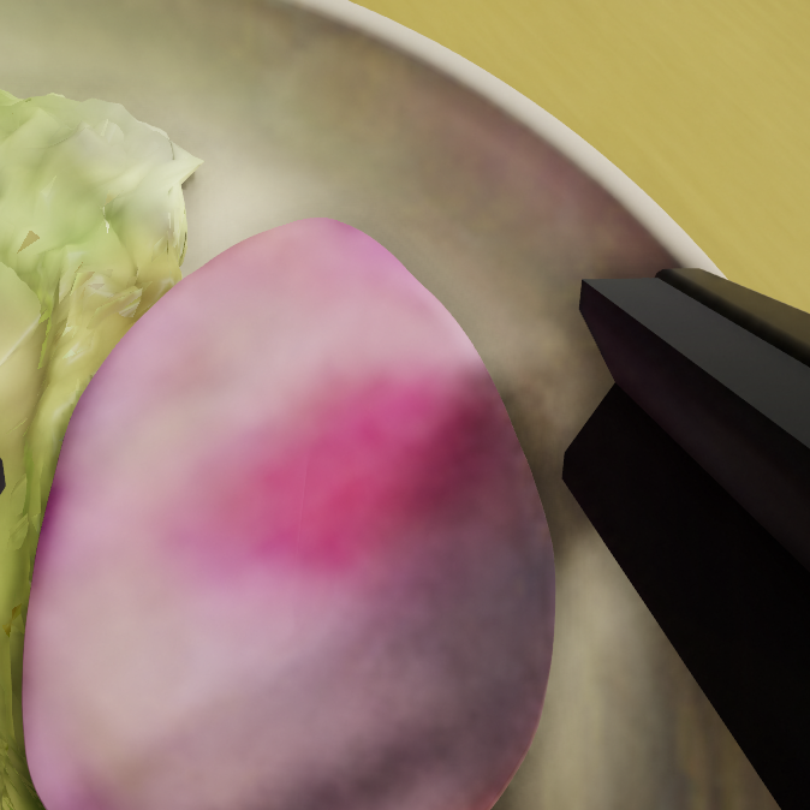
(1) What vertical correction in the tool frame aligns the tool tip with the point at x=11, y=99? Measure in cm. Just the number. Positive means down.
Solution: -2.6
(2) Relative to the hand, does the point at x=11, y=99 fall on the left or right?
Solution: left
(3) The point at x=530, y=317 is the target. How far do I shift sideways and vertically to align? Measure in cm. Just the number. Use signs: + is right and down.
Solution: 3.1, -0.2
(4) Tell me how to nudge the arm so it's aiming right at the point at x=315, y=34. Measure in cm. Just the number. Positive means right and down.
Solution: 0.4, -3.4
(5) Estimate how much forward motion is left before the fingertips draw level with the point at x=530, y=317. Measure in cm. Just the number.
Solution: 1.6
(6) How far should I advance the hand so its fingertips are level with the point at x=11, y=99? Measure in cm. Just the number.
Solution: 4.6
